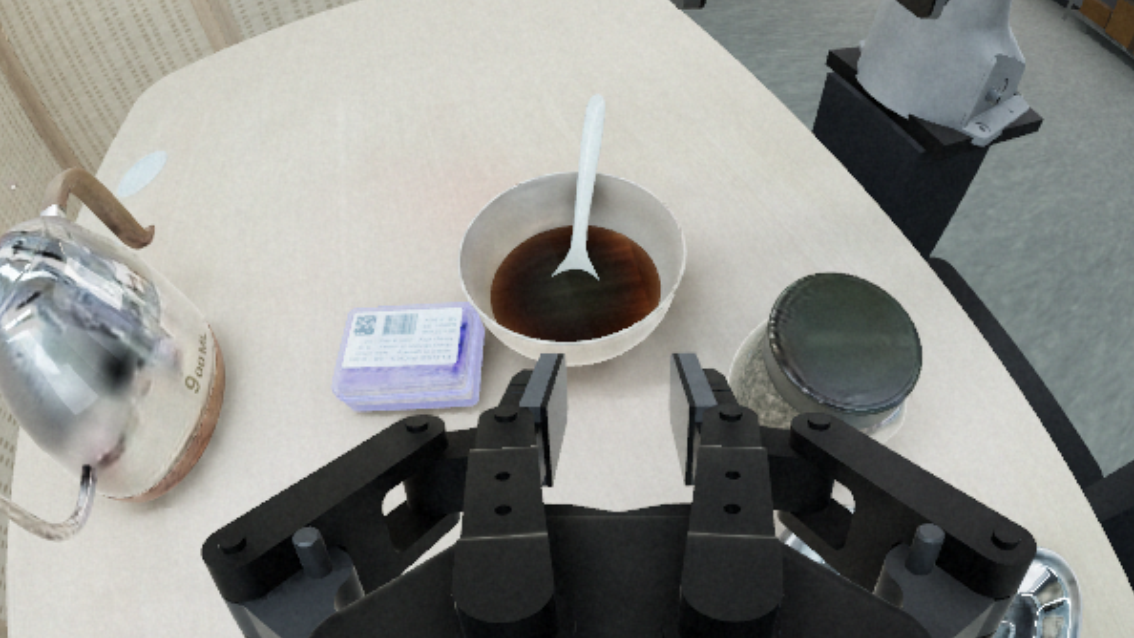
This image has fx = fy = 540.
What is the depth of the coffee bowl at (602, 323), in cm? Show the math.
True span ≈ 11.7 cm
Opposite edges: (458, 268), (684, 268)
Apparent span = 684 − 458 = 226 px
Depth = focal length × true span / apparent span = 540 × 11.7 / 226 = 28.0 cm
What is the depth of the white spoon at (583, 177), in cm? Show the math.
True span ≈ 10.4 cm
Opposite edges: (576, 268), (590, 97)
Apparent span = √((590 − 576)² + (268 − 97)²) = 172 px
Depth = focal length × true span / apparent span = 540 × 10.4 / 172 = 32.7 cm
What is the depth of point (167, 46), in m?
0.715
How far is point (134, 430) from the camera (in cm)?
19.4
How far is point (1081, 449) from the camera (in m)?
0.729
